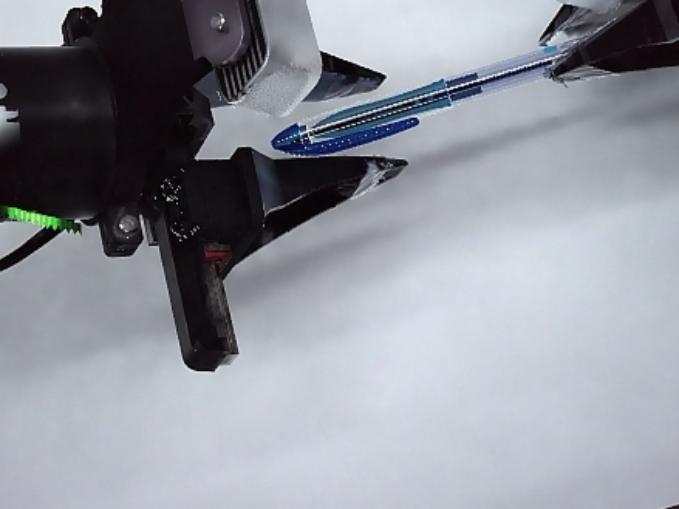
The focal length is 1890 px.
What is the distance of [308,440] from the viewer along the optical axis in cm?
70.0

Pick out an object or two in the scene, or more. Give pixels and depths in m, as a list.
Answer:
- blue pen (498, 78): 0.665 m

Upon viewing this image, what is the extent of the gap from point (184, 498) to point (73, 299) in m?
0.094

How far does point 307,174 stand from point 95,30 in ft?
0.281

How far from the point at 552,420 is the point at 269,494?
107 mm

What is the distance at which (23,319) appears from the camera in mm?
742

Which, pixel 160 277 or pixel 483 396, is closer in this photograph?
pixel 483 396

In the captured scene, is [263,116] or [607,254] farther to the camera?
[263,116]

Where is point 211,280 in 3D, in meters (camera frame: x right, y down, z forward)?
(-0.042, 0.009, 0.615)

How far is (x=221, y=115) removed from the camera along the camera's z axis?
751 mm

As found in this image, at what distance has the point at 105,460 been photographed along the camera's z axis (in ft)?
2.346

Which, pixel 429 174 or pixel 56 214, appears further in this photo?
pixel 429 174

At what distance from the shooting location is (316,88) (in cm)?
67.2

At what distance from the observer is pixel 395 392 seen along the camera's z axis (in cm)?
69.8

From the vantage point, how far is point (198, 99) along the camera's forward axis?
627 millimetres

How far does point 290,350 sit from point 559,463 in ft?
0.363

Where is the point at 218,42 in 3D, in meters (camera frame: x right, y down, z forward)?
(-0.035, -0.062, 0.552)

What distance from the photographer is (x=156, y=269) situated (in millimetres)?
736
